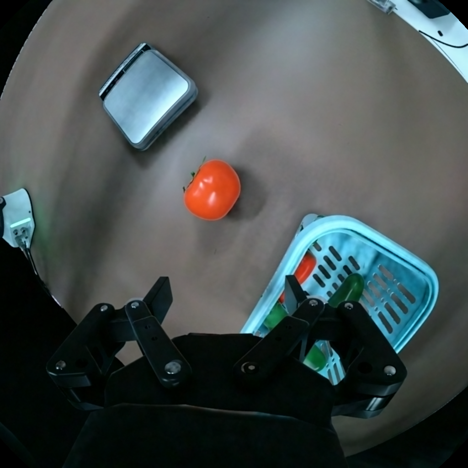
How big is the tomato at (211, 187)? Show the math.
True size ~ 7.9 cm
Opposite edges: (195, 215), (227, 163)
Size in the image = sqrt((227 - 195)**2 + (215 - 163)**2) = 61 px
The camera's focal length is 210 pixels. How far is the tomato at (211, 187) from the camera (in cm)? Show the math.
Distance from the camera = focal length * true size / size in the image = 210 * 7.9 / 61 = 27.2 cm
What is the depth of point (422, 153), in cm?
24.6
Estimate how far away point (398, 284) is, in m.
0.31
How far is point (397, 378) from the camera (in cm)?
4.6
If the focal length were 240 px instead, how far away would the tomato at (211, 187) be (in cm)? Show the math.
Distance from the camera = focal length * true size / size in the image = 240 * 7.9 / 61 = 31.1 cm
